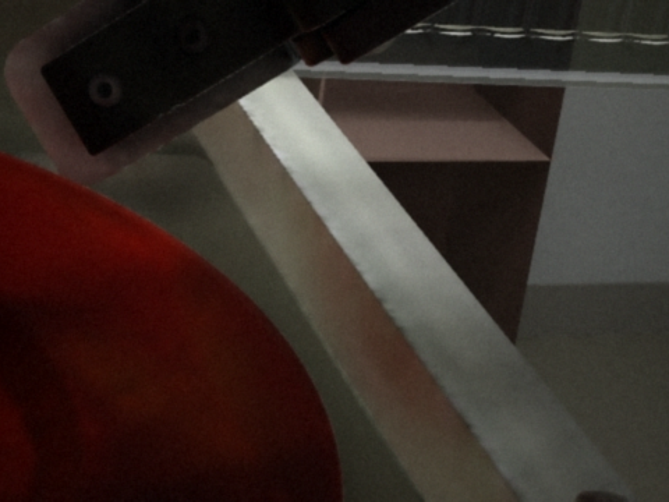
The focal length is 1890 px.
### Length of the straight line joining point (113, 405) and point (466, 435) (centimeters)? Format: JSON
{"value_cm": 6.6}

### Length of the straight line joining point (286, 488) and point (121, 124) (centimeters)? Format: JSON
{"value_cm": 6.4}

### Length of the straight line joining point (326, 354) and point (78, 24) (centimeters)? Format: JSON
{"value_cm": 12.2}

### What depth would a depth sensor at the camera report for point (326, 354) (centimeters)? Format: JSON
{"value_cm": 35.8}

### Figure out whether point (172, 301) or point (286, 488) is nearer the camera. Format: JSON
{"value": "point (286, 488)"}

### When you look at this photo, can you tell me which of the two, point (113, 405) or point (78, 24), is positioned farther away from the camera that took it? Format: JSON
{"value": "point (113, 405)"}

